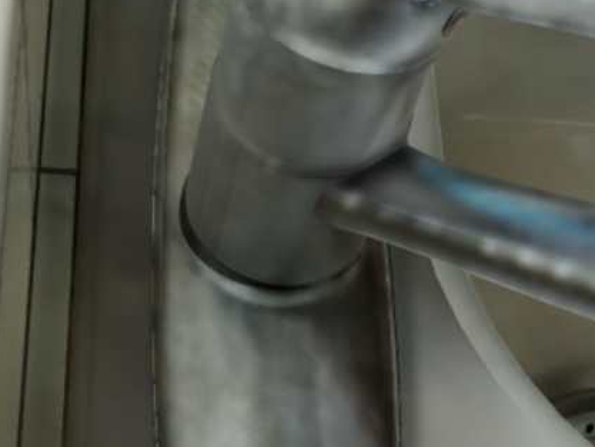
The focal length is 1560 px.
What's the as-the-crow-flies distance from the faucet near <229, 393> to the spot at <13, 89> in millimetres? 93 mm
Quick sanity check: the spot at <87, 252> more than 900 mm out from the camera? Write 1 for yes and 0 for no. 0
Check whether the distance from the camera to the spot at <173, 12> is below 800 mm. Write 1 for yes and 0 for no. 1
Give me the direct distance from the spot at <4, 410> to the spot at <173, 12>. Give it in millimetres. 159 mm
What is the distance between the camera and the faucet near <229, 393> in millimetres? 374 mm
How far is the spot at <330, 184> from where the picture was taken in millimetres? 356 mm
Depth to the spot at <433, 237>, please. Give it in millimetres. 333 mm
